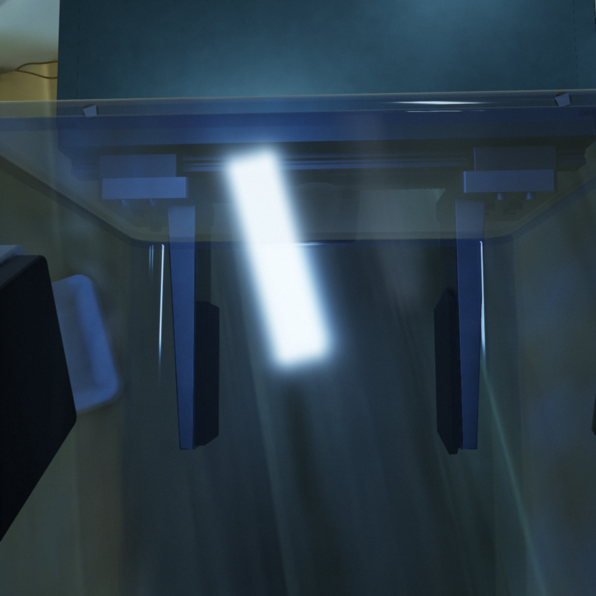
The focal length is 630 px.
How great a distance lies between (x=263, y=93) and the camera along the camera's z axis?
174 millimetres

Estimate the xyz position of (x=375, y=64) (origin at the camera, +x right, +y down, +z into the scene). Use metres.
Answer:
(0.021, -0.065, 0.173)

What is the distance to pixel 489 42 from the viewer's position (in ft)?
0.565

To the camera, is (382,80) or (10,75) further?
(10,75)

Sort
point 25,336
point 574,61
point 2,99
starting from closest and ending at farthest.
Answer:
point 25,336 → point 574,61 → point 2,99

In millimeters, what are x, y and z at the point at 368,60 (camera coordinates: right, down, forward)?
(20, -66, 173)

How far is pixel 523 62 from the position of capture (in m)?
0.171

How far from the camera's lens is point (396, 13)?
0.572 ft

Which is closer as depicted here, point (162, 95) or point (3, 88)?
point (162, 95)

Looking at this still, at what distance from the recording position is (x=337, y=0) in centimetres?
17.5

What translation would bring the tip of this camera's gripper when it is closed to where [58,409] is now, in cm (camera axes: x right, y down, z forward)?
(-3.2, 0.8, 0.0)

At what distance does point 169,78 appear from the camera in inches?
6.91

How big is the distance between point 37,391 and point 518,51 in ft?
0.515

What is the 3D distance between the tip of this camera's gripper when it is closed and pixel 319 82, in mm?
118

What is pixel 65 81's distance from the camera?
6.96 inches

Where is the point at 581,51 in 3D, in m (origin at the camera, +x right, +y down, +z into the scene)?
(0.077, -0.067, 0.171)

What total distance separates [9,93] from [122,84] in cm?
45.1

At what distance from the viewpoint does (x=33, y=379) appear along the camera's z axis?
68 millimetres

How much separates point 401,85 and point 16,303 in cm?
13.6

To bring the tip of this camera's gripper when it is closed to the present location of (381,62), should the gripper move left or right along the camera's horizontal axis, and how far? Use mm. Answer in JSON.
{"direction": "right", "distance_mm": 20}

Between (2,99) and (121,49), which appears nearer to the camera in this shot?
(121,49)

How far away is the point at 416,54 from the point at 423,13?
1.2 cm

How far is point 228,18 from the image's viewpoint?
0.579 feet

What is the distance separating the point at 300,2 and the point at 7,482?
155 mm

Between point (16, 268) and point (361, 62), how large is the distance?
133 mm

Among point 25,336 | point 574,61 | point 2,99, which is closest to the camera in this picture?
point 25,336
